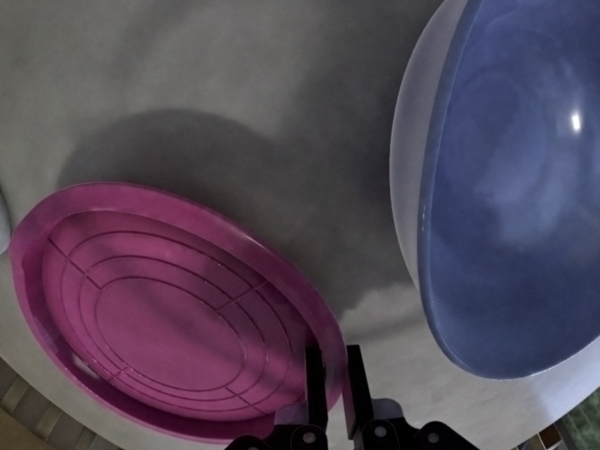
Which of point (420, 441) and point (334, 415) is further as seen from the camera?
point (334, 415)

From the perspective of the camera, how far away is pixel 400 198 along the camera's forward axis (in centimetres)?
6.8

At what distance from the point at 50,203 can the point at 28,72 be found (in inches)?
3.64

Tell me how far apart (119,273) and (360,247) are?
0.112 m

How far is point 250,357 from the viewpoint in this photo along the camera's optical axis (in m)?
0.130

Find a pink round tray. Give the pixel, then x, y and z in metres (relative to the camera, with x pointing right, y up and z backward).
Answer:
(189, 285), at (-0.045, -0.025, -0.112)

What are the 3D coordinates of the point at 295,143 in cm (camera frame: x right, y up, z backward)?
(-0.2, 3.4, -11.9)

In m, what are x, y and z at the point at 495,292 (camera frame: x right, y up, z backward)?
(0.090, -0.030, -0.113)

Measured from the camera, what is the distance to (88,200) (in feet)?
0.262

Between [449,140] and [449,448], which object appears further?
[449,140]

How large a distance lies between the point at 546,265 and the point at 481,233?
4.3cm

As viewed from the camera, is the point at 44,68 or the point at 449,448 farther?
the point at 44,68

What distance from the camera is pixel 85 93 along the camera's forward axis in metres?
0.104

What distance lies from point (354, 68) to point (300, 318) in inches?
4.11

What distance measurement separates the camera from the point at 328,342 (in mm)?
104

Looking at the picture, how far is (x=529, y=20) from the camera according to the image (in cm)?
7.2

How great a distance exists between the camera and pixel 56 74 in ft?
0.319

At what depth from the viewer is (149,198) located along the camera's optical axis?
0.080 metres
